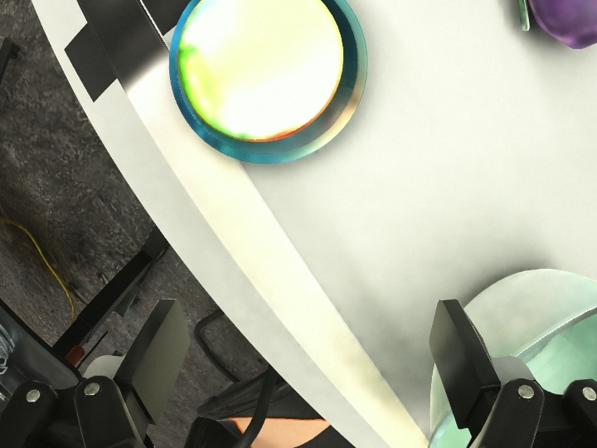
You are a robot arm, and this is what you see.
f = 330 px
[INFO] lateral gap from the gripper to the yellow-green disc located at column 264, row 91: 1.9 cm left
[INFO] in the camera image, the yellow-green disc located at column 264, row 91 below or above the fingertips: above
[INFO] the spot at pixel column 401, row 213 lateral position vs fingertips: 4.9 cm right
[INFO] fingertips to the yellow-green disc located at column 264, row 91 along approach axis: 4.1 cm
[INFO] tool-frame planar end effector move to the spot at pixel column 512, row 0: 11.1 cm right, then 13.3 cm up
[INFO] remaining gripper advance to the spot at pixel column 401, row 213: 7.1 cm
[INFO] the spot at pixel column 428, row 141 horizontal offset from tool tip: 6.1 cm right
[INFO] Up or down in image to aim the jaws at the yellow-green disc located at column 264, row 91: up
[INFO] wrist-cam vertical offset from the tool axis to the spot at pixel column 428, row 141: 4.6 cm up
